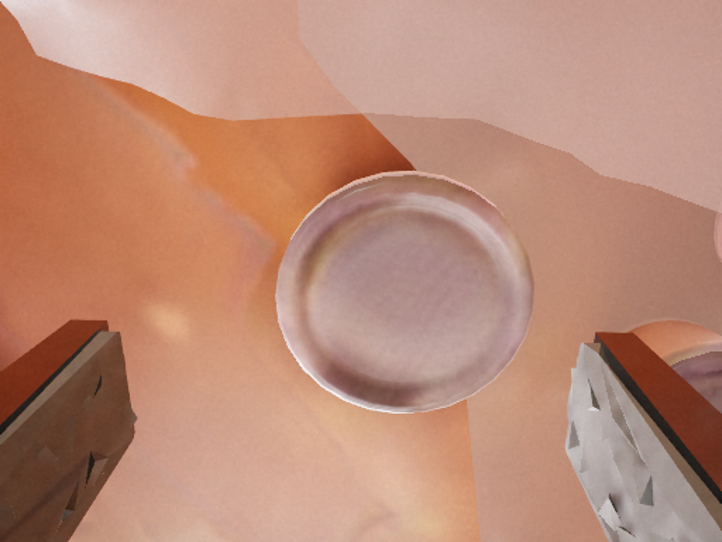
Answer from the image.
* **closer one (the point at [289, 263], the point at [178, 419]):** point at [289, 263]
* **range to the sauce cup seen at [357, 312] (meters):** 0.094
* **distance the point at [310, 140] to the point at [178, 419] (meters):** 0.070
